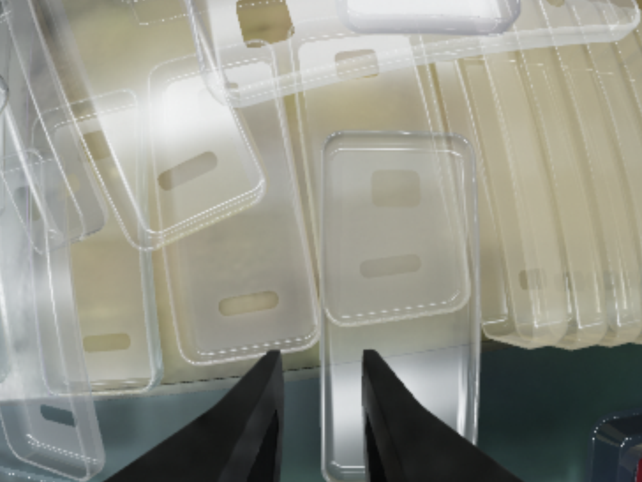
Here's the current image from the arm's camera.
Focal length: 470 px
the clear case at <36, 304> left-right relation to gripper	left
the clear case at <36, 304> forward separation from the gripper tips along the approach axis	45 millimetres
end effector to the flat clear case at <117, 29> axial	80 millimetres
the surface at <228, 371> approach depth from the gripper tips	50 millimetres
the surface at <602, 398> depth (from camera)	177 millimetres
